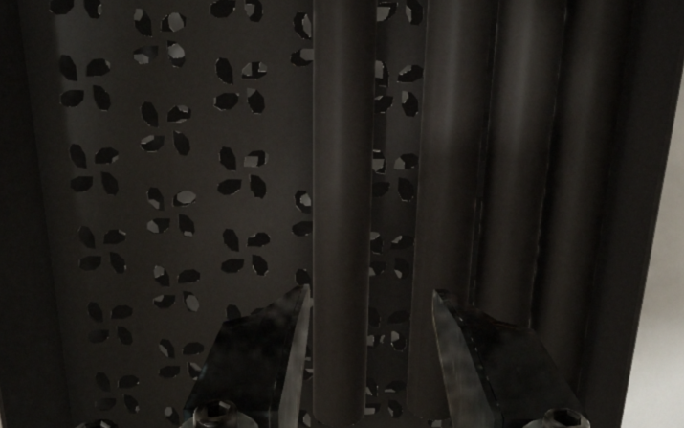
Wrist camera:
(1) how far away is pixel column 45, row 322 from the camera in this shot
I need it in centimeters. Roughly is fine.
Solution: 21
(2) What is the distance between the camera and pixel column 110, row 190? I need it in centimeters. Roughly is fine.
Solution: 25
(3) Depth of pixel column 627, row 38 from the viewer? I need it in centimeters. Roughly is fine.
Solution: 17
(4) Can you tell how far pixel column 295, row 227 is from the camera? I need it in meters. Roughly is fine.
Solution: 0.25
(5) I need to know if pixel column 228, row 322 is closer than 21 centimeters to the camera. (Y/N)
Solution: Y
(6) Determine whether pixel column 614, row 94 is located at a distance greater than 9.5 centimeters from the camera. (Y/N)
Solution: Y
